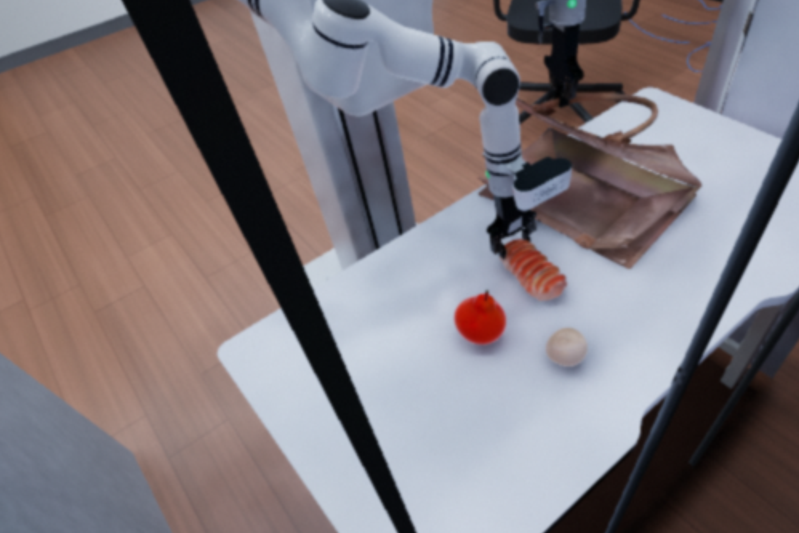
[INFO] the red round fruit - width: 8 centimetres.
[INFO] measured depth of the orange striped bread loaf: 96 centimetres.
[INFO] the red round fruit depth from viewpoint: 86 centimetres.
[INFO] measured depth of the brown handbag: 107 centimetres.
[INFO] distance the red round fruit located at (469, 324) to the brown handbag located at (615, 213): 43 centimetres.
